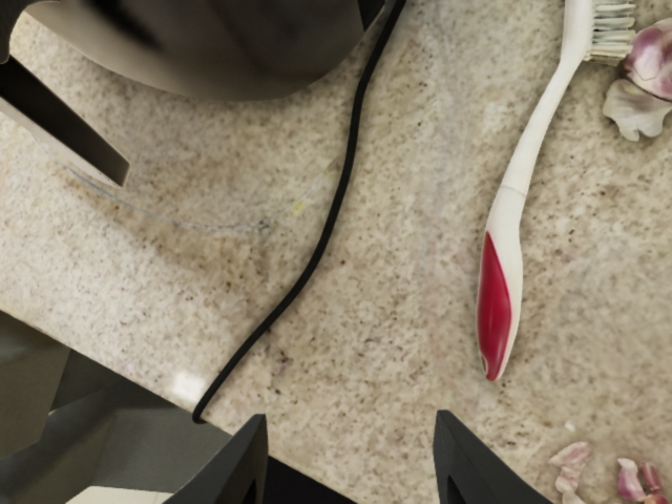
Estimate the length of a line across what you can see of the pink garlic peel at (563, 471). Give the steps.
Real span ~ 3.1 cm
Endpoints: (556, 488), (578, 442)
Span in pixels = sqrt((578 - 556)**2 + (488 - 442)**2) = 51 px
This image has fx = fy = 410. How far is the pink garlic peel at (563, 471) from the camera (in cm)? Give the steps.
Distance from the camera = focal length * real span / span in pixels = 410 * 3.1 / 51 = 24.9 cm
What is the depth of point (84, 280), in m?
0.32
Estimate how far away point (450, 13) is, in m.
0.25
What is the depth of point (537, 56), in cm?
24.4
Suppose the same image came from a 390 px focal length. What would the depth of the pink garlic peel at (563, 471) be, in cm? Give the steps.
Distance from the camera = focal length * real span / span in pixels = 390 * 3.1 / 51 = 23.7 cm
